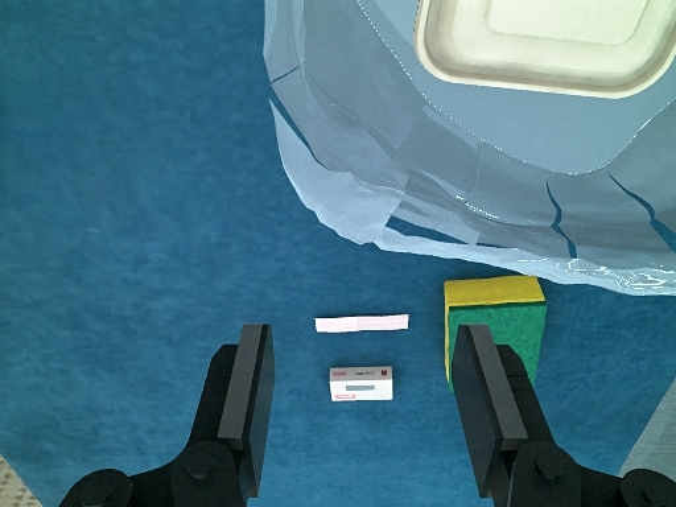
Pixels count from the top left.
what is distance of the pale pink strip located at x=387, y=325 to the camera
A. 45 centimetres B. 84 centimetres C. 157 centimetres

A

what is distance of the small white box located at x=371, y=384 to the camera
A. 48 centimetres B. 33 centimetres C. 23 centimetres

A

what is distance of the spot at x=329, y=466 to the camera
A. 61 centimetres B. 31 centimetres

A

what is distance of the spot at x=322, y=490 to the camera
A. 64 centimetres B. 33 centimetres

A

